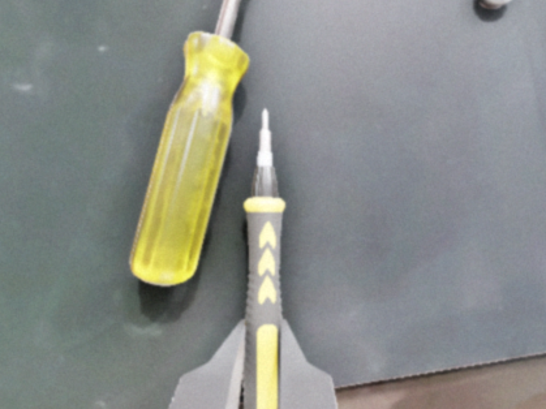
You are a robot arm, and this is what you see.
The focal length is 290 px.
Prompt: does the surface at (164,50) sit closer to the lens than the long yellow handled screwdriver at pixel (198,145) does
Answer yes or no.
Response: No

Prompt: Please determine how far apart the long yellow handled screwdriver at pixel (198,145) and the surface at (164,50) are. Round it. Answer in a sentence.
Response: The actual distance between the long yellow handled screwdriver at pixel (198,145) and the surface at (164,50) is close to 0.05 meters.

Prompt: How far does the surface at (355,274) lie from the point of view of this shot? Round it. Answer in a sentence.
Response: The distance between the camera and the surface at (355,274) comes out to 0.11 meters.

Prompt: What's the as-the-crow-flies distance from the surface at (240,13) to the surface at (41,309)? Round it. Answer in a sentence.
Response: The real-world distance between the surface at (240,13) and the surface at (41,309) is approximately 0.14 meters.

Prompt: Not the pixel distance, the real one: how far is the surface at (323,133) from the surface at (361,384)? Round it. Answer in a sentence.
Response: Measured in 3D, the distance from the surface at (323,133) to the surface at (361,384) is 0.10 meters.

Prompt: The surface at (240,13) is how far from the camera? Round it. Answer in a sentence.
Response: The photo places the surface at (240,13) at a depth of 0.12 meters.

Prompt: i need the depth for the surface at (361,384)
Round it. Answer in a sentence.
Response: By my estimate, the surface at (361,384) is 0.12 meters from the camera.

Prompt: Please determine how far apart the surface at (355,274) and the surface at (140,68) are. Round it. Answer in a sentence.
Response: The distance from the surface at (355,274) to the surface at (140,68) is 0.12 meters.

